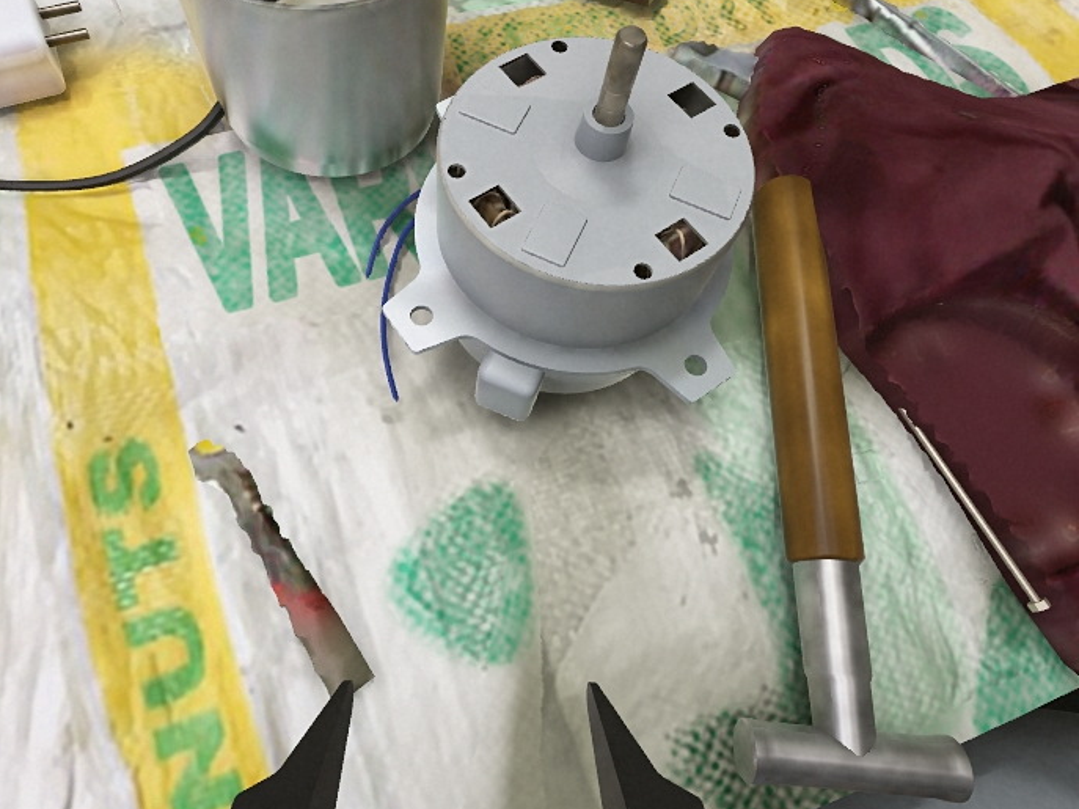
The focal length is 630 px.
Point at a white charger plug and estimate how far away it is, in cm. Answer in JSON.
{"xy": [16, 62], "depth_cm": 27.5}
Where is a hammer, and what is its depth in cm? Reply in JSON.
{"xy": [782, 211], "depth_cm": 26.9}
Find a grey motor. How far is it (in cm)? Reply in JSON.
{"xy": [613, 223], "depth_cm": 19.1}
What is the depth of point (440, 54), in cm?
27.0
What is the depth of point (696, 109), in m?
0.222
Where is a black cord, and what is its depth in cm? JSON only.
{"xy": [128, 175], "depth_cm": 28.0}
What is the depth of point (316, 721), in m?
0.121
